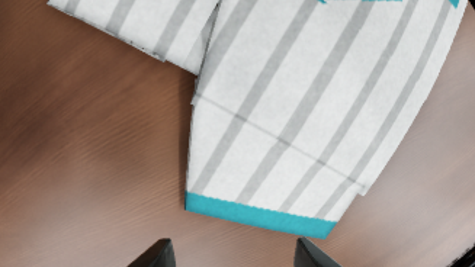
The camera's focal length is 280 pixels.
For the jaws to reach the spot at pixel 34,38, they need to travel 107 millimeters left, 83 millimeters up and 58 millimeters forward.
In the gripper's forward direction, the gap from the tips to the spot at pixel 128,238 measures 59 millimeters.
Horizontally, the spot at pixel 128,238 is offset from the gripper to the left.
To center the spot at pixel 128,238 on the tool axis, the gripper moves 66 millimeters left and 47 millimeters down.
